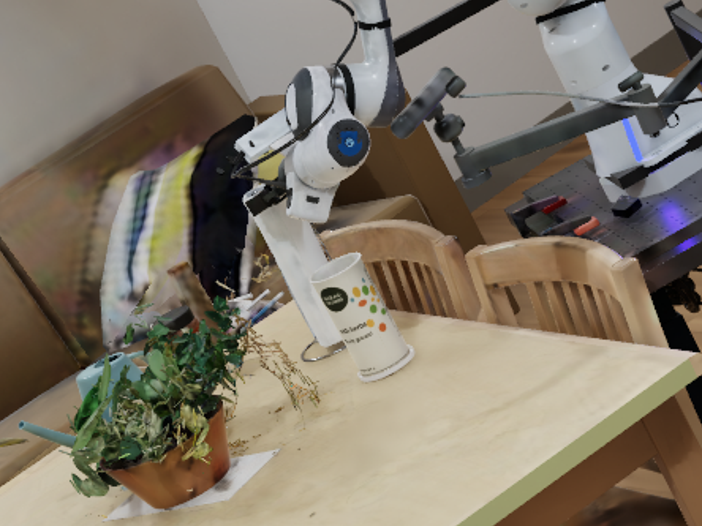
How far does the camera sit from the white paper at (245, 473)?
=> 4.12 m.
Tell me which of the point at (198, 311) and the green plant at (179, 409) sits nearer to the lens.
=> The green plant at (179, 409).
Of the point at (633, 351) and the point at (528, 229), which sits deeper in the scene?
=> The point at (528, 229).
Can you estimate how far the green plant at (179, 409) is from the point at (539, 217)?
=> 0.75 m.
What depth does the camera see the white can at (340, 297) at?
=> 4.18 m.
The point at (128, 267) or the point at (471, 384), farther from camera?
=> The point at (128, 267).
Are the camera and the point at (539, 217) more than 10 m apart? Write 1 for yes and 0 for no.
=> 0
